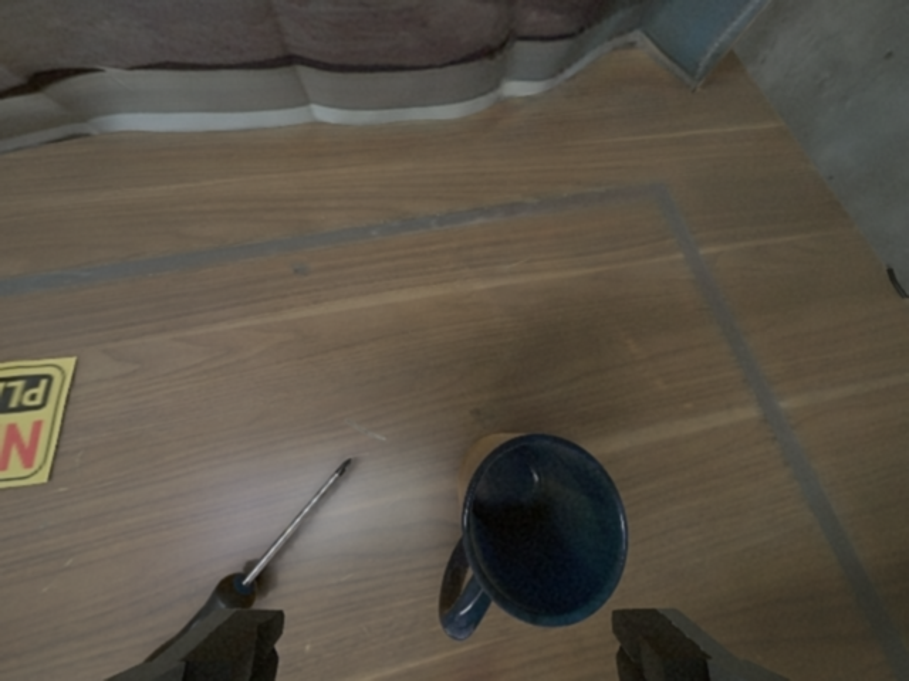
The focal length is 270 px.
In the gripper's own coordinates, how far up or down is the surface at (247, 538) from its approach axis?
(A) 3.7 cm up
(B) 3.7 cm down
(B)
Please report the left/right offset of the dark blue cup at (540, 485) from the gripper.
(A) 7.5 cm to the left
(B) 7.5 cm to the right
(B)
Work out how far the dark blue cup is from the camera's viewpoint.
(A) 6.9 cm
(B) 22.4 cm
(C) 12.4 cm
(B)
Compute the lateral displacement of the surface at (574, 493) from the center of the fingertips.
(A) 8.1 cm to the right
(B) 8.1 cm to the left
(A)
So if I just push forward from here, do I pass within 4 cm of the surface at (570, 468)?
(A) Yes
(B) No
(B)
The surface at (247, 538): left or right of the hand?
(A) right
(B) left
(B)
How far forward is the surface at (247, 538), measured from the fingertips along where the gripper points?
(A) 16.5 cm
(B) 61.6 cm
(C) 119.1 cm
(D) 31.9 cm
(A)
